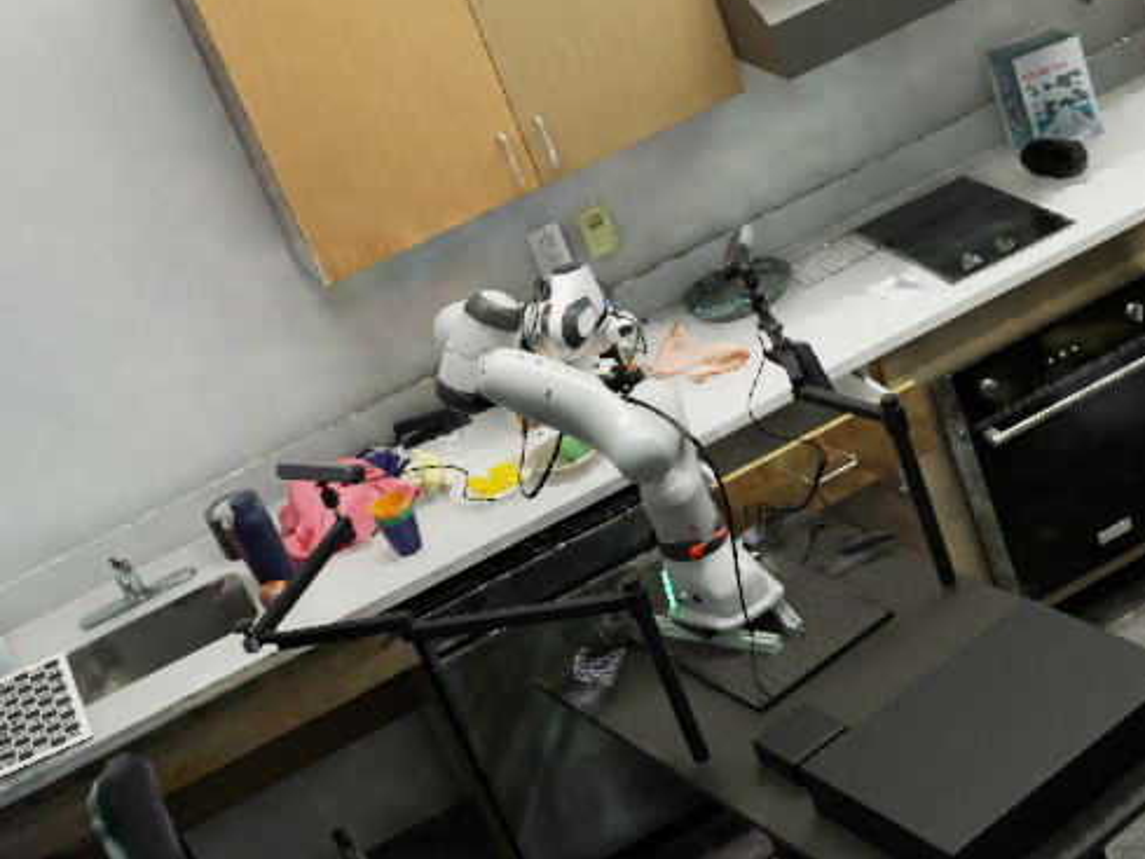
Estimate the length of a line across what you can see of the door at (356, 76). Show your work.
Physical size ≈ 46.1 cm
Endpoints: (250, 125), (475, 22)
Size in pixels = √((475 - 250)² + (125 - 22)²) = 247 px
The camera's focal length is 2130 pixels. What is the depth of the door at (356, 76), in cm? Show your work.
Distance from the camera = focal length × physical size / size in pixels = 2130 × 46.1 / 247 = 397.5 cm
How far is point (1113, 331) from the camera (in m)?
4.45
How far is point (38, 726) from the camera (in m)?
3.95
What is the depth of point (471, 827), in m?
4.82
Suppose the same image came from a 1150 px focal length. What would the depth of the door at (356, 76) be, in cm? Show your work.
Distance from the camera = focal length × physical size / size in pixels = 1150 × 46.1 / 247 = 214.6 cm
